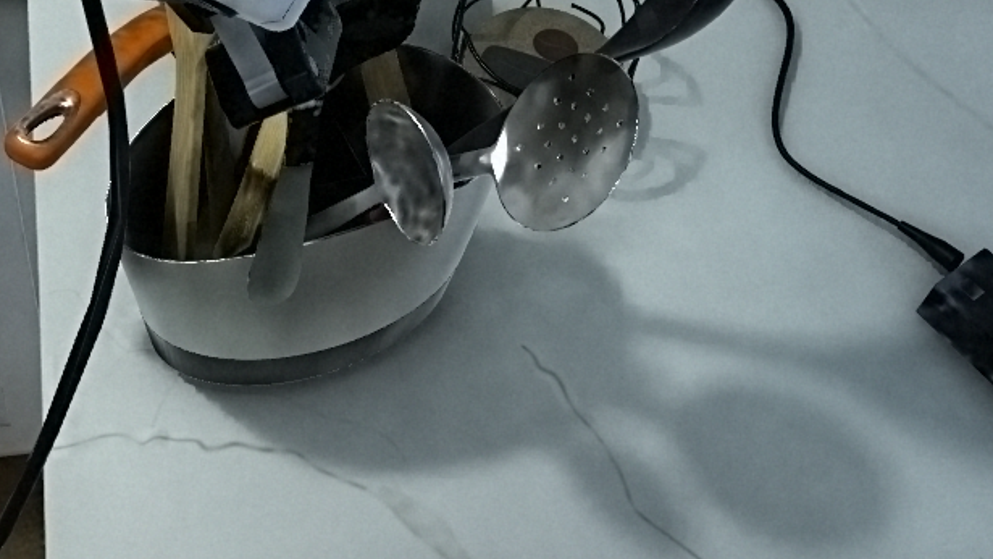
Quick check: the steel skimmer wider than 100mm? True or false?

false

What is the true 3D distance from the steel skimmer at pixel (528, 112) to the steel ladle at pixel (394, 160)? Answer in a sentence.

I get 68mm.

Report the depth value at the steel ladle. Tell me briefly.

Estimated at 678mm.

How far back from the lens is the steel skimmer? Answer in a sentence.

That's 690mm.

